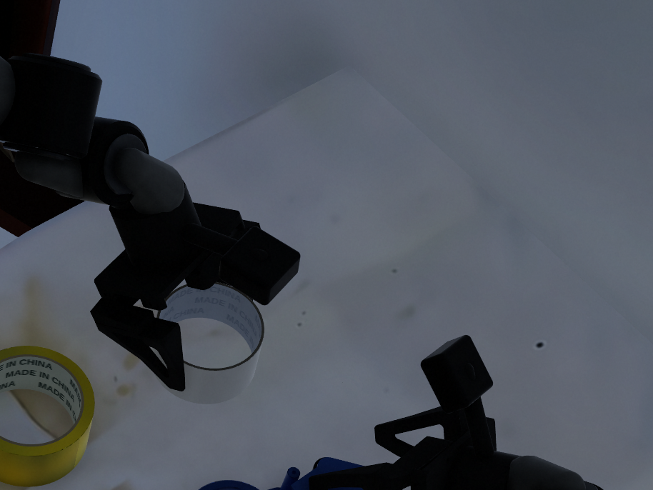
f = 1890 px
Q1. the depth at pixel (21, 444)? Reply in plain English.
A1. The distance from the camera to pixel (21, 444) is 1.37 m.

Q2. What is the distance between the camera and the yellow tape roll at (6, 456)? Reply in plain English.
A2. The range from the camera to the yellow tape roll at (6, 456) is 1.37 m.

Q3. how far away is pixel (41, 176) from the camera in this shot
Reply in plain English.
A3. The estimated depth of pixel (41, 176) from the camera is 1.24 m.

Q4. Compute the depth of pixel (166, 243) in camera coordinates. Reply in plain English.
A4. Pixel (166, 243) appears at a camera distance of 1.32 m.

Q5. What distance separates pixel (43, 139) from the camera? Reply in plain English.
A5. In this image, the depth of pixel (43, 139) is roughly 1.21 m.

